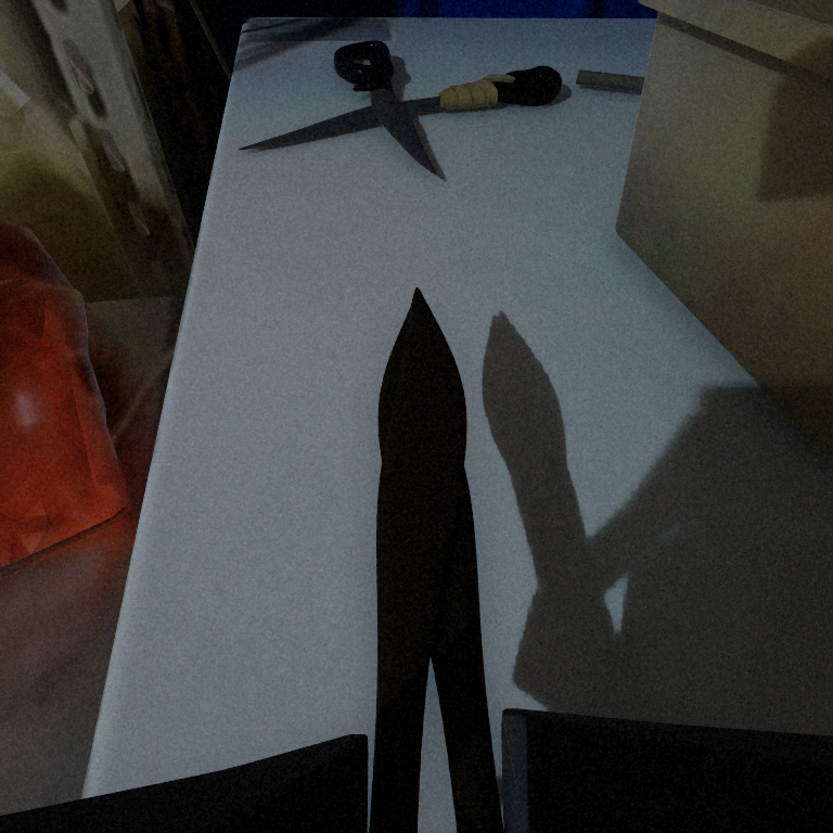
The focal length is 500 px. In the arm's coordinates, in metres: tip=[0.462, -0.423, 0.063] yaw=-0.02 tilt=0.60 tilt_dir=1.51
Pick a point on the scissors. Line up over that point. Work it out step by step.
Scissors: pixel (424, 550)
Where the gripper would land: (423, 801)
Offset right in the picture ≈ -0.002 m
Offset up in the picture ≈ 0.031 m
Picture right, in the arm's axes = (cos(yaw), sin(yaw)) = (cos(-0.02), sin(-0.02)) = (1.000, -0.020)
Picture up, in the arm's axes = (-sin(yaw), cos(yaw)) = (0.020, 1.000)
Move = offset right * picture right + offset up * picture up = -0.002 * (1.000, -0.020) + 0.031 * (0.020, 1.000) = (-0.001, 0.031) m
Goal = tip + move = (0.462, -0.423) + (-0.001, 0.031) = (0.461, -0.392) m
Distance to move = sqrt((-0.001)^2 + 0.031^2) = 0.031 m
Lined up before the move (within 0.02 m)? 0.031 >= 0.02, so no
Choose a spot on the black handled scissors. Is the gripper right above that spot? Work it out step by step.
Black handled scissors: pixel (387, 103)
Where the gripper would land: (423, 801)
Offset right in the picture ≈ -0.021 m
Offset up in the picture ≈ 0.345 m
Picture right, in the arm's axes = (cos(yaw), sin(yaw)) = (cos(-0.02), sin(-0.02)) = (1.000, -0.020)
Picture up, in the arm's axes = (-sin(yaw), cos(yaw)) = (0.020, 1.000)
Move = offset right * picture right + offset up * picture up = -0.021 * (1.000, -0.020) + 0.345 * (0.020, 1.000) = (-0.014, 0.345) m
Goal = tip + move = (0.462, -0.423) + (-0.014, 0.345) = (0.448, -0.078) m
Distance to move = sqrt((-0.014)^2 + 0.345^2) = 0.345 m
Lined up (within 0.02 m)? 0.345 >= 0.02, so no
